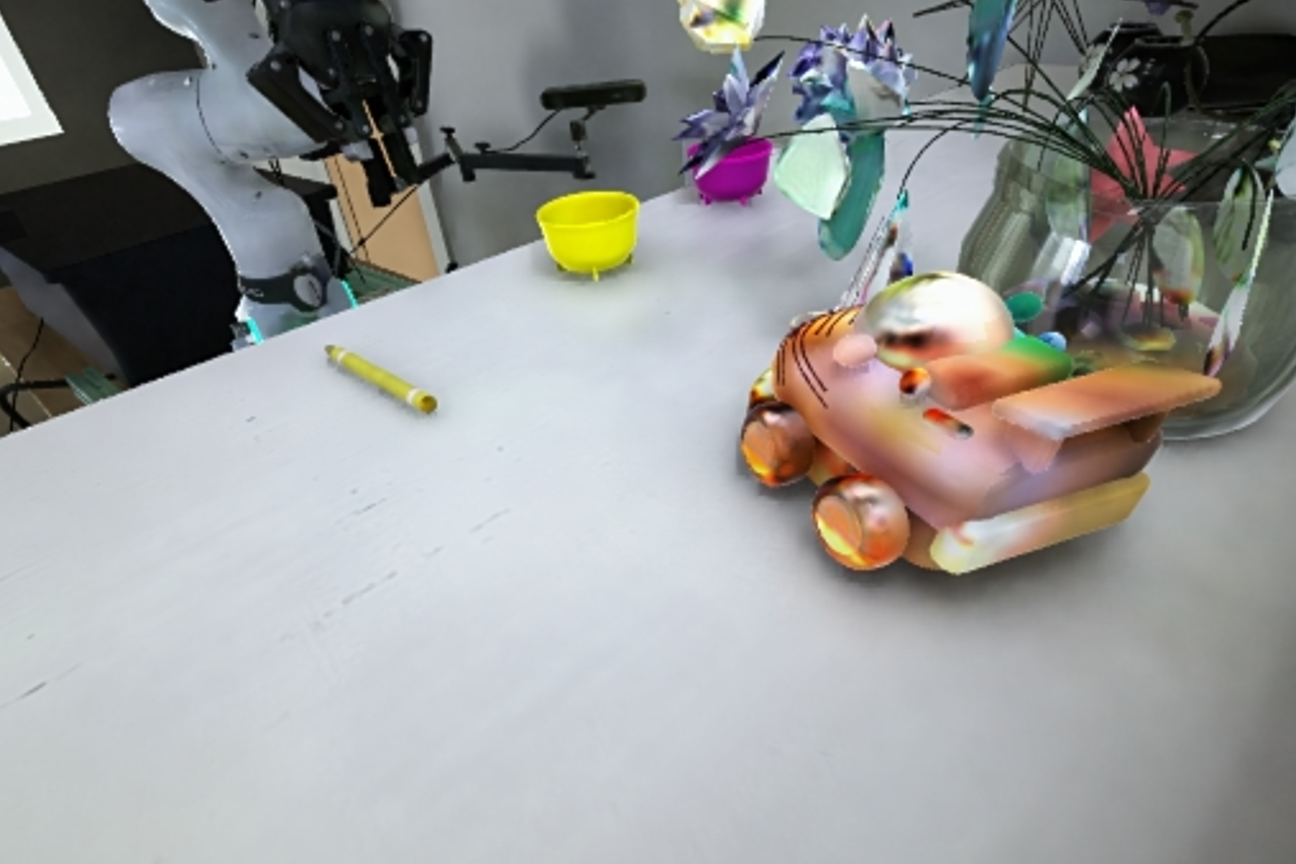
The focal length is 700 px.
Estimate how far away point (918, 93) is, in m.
0.913
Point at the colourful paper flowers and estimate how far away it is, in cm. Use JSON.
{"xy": [1253, 216], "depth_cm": 19.1}
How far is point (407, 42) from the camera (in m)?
0.491
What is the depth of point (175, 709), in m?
0.189
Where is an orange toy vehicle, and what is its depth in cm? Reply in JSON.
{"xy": [916, 453], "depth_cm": 18.4}
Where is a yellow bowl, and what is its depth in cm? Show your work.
Location: (581, 218)
Endpoints: (544, 235), (635, 235)
Size in the image = 635 - 544 = 91 px
Physical size: about 5.2 cm
Distance from the camera = focal length * physical size / size in the image = 700 * 5.2 / 91 = 40.0 cm
